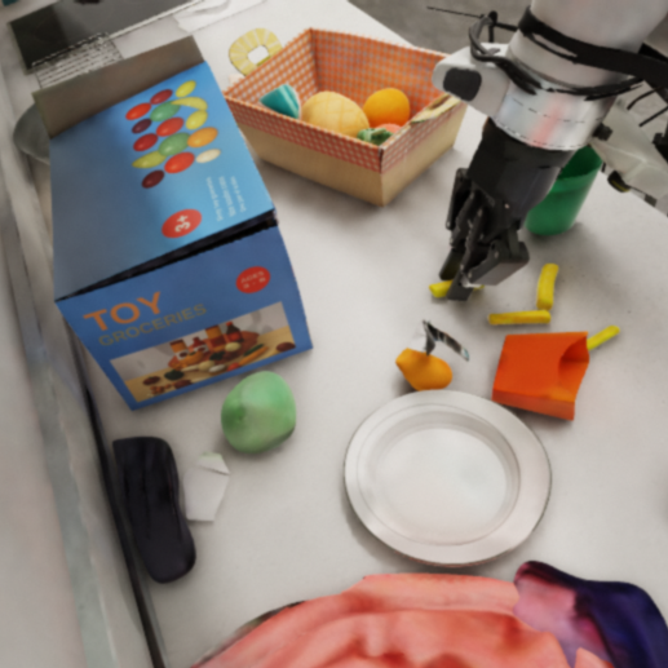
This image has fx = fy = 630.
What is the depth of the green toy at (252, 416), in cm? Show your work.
Physical span ≈ 7.0 cm
Edge pixels: (223, 431), (293, 396)
Span in pixels = sqrt((293 - 223)^2 + (431 - 396)^2) = 78 px
Distance = focal length * physical span / span in pixels = 630 * 7.0 / 78 = 56.5 cm
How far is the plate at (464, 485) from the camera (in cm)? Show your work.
Physical span ≈ 15.9 cm
Edge pixels: (344, 478), (551, 478)
Span in pixels = 551 - 344 = 207 px
Distance = focal length * physical span / span in pixels = 630 * 15.9 / 207 = 48.4 cm
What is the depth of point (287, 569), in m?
0.512
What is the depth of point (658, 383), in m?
0.535
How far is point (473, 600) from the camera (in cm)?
45.6
